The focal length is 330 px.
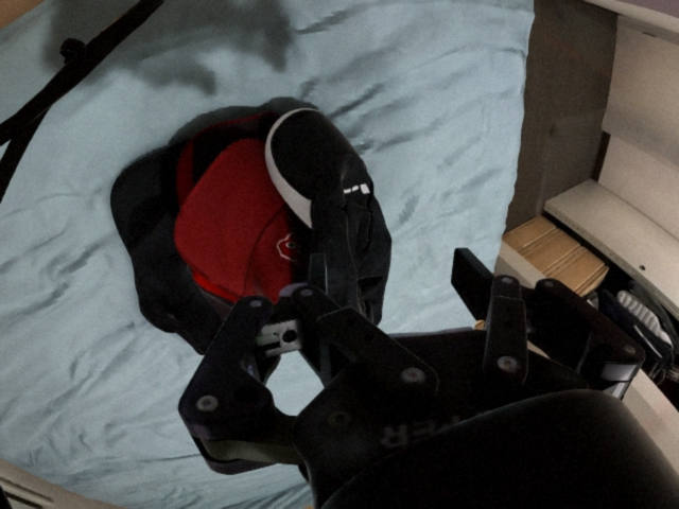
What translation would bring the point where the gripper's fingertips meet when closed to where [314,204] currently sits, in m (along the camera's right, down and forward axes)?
(-0.047, -0.047, 0.097)

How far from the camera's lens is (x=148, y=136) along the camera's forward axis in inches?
10.98

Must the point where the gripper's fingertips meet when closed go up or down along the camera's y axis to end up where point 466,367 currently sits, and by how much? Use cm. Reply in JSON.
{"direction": "down", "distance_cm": 2.6}

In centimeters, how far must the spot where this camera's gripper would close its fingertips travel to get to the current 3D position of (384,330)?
54.4

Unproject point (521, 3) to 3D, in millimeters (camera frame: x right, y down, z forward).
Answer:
(271, -374, 334)

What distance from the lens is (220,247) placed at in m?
0.279

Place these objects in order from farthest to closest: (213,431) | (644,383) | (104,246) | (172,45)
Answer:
(644,383) → (104,246) → (172,45) → (213,431)

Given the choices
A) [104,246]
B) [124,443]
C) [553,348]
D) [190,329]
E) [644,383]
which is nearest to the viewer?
[553,348]

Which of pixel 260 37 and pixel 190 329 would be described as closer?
pixel 260 37

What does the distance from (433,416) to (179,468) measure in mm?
1012

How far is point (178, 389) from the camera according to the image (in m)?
0.557

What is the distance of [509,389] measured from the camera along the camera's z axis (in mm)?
68

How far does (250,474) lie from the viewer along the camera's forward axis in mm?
964

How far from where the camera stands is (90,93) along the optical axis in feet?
0.715

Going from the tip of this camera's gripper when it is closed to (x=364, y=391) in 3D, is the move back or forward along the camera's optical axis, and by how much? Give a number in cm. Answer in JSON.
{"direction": "back", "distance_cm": 9.6}

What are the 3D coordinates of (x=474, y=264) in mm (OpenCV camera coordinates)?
(62, 5, 142)

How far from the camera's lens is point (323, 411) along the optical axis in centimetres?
7.1

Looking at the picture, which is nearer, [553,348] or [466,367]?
[466,367]

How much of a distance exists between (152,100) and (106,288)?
0.816ft

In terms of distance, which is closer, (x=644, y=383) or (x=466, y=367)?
(x=466, y=367)

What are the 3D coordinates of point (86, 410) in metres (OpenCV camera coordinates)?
(-0.510, 0.315, 0.469)

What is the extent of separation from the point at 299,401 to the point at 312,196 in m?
0.614

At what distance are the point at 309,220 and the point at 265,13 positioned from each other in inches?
8.15

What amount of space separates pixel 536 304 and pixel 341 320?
82 millimetres

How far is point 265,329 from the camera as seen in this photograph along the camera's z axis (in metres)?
0.112

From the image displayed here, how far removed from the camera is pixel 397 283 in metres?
0.633

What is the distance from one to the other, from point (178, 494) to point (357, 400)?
1.329m
